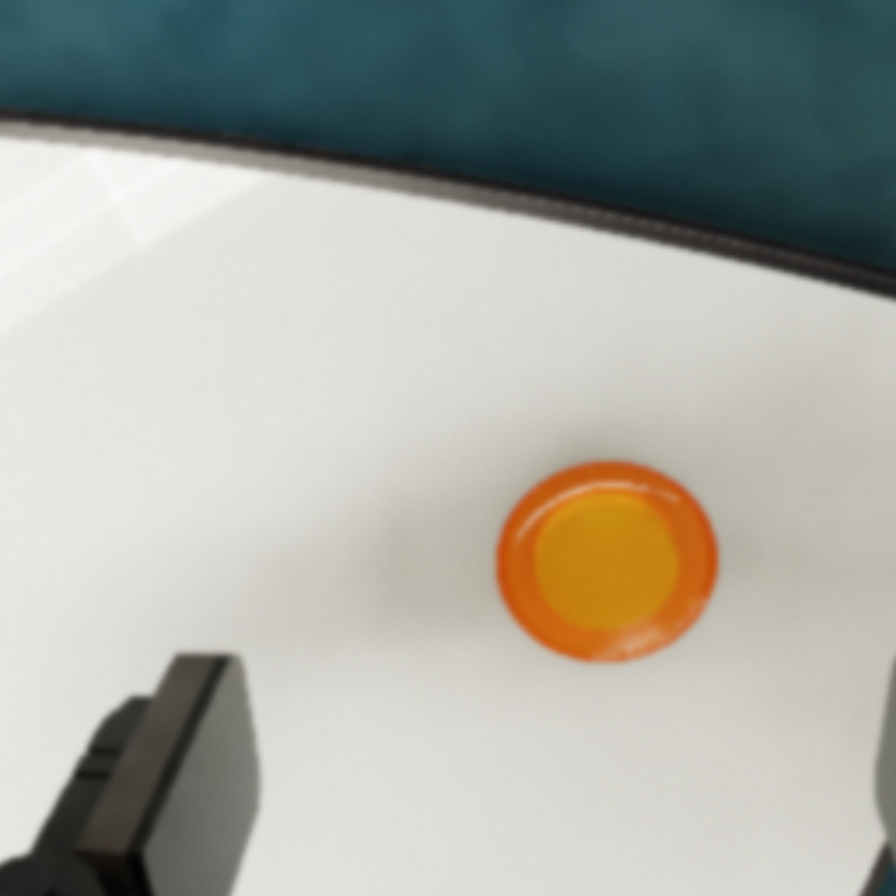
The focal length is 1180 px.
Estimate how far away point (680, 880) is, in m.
0.184
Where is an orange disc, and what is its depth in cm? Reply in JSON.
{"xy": [635, 558], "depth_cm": 14.8}
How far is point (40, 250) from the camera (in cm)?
13.8
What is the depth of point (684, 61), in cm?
13.3
